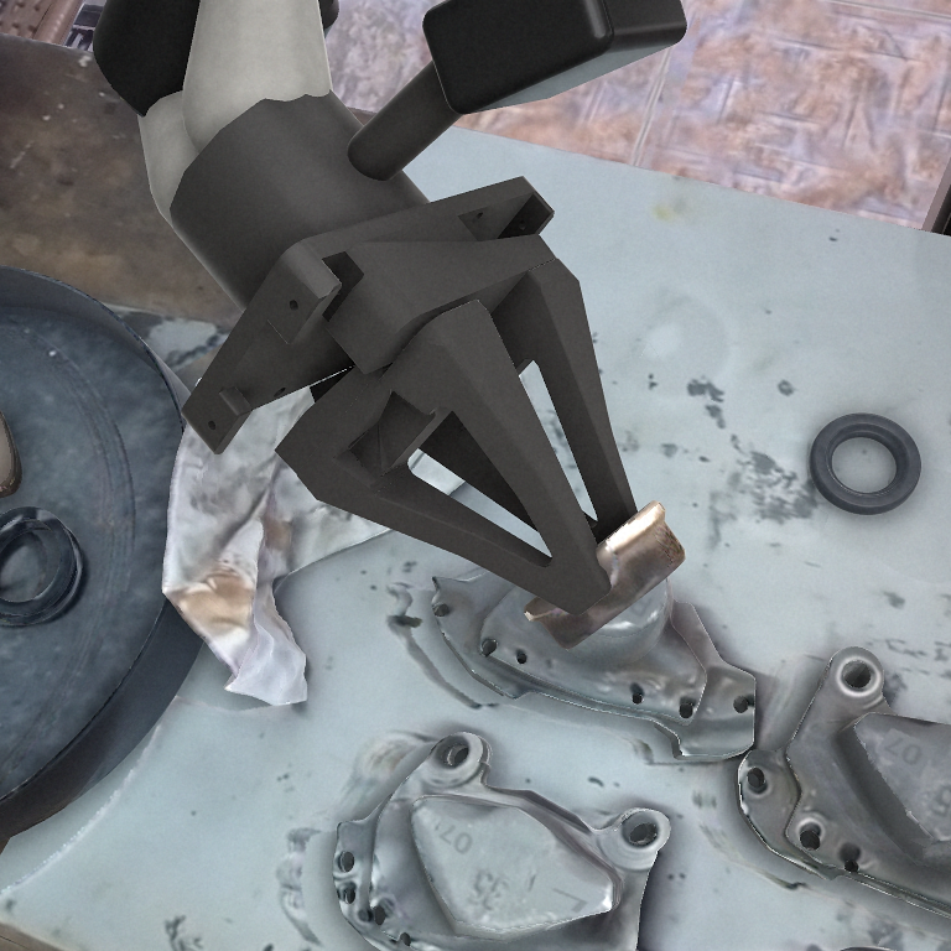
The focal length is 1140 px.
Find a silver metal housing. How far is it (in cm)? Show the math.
Position in the image: (424, 866)
Edges: (336, 841), (665, 841)
Size in pixels = 665 - 336 = 329 px
Real size ≈ 11.9 cm
Depth = focal length × real size / size in pixels = 1140 × 11.9 / 329 = 41.2 cm
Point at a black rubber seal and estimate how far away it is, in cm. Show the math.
Position in the image: (900, 447)
Edges: (808, 463), (921, 463)
Size in pixels = 921 - 808 = 113 px
Real size ≈ 4.5 cm
Depth = focal length × real size / size in pixels = 1140 × 4.5 / 113 = 45.4 cm
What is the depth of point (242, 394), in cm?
28.3
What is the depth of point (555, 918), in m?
0.373
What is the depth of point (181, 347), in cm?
54.1
